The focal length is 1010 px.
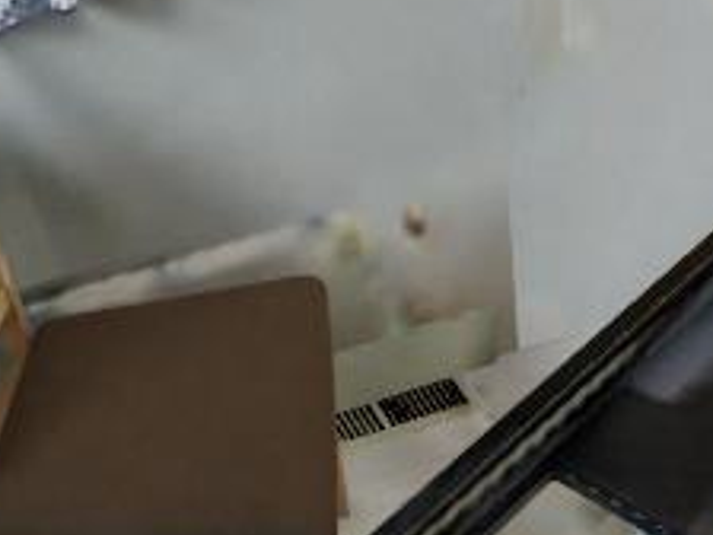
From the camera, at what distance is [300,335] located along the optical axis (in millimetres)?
1287

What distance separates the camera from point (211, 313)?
4.363ft

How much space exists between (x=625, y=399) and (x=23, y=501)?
0.91m

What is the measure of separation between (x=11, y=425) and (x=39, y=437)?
5.4 centimetres

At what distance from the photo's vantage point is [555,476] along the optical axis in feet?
1.06

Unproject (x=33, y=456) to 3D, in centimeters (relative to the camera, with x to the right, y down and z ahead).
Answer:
(-37.1, 21.9, 114.8)

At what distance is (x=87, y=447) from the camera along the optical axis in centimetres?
115.3

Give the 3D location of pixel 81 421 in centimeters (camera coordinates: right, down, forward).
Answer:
(-32.5, 18.3, 118.5)

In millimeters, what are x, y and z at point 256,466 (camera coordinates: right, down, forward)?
(-112, 210, 1115)

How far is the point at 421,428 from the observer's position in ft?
5.75

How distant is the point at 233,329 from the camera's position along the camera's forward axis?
51.12 inches

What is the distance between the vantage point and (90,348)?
1.29 m

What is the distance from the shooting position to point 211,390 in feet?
3.98

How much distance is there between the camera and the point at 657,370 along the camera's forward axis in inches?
13.80
